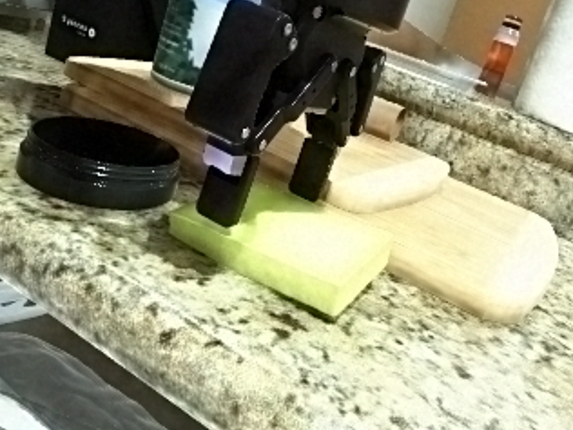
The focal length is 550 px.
- In this picture, how far from the camera is the yellow sponge at [272, 227]? Reply in plain English.
- The distance from the camera to the yellow sponge at [272, 227] is 31.9 centimeters.
- How far back from the lens is the spot at pixel [98, 117]? Reply in plain English.
- Measured from the camera, the spot at pixel [98, 117] is 47.9 centimeters away.
- Please report the distance between the lens and the spot at pixel [408, 345]. Reply in plain English.
- The picture puts the spot at pixel [408, 345] at a depth of 29.2 centimeters.
